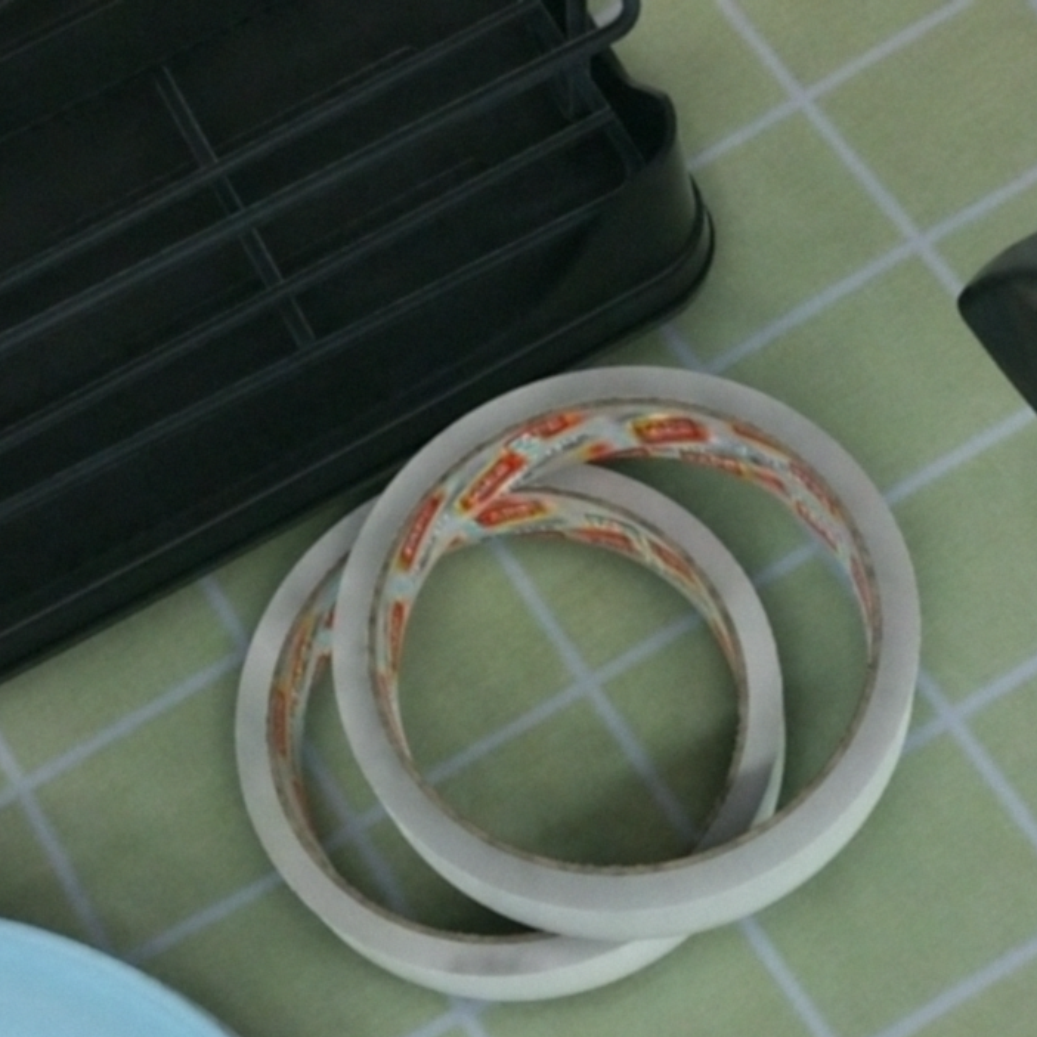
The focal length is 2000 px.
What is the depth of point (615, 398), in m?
0.32
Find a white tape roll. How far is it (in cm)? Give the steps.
Location: (858, 774)
Endpoints: (332, 653), (918, 653)
Size in pixels = 918 − 332 = 586 px
Physical size ≈ 9.1 cm
Distance from the camera = focal length × physical size ÷ size in pixels = 2000 × 9.1 ÷ 586 = 31.1 cm
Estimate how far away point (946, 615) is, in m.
0.34
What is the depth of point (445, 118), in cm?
29.7
